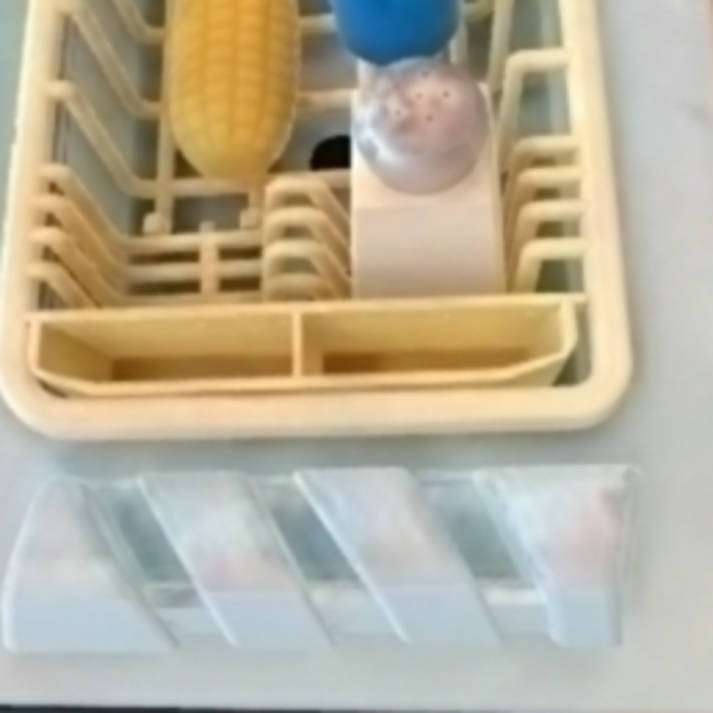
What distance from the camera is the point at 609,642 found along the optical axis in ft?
0.81

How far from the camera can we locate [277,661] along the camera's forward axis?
0.25 meters

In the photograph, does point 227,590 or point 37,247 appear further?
point 37,247

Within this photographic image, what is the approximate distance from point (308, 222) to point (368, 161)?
1.83 inches

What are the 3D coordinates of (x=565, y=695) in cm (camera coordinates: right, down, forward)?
(3.7, 6.0, 24.6)

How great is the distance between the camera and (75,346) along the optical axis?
11.39 inches

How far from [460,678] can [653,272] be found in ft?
0.29

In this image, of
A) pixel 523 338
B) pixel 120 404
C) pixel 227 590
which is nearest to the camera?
pixel 227 590

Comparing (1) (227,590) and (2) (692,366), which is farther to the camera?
(2) (692,366)

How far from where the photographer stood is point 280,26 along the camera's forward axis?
32.5 centimetres

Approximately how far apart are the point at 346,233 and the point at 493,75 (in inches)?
2.37

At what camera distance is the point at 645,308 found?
27.0 centimetres

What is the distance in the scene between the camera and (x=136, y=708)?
0.25 metres

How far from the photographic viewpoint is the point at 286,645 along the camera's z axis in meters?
0.25

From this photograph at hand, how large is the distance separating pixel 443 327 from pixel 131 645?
0.302 ft

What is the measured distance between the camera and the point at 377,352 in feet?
1.00

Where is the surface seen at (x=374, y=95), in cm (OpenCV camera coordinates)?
(0.3, -4.9, 24.3)
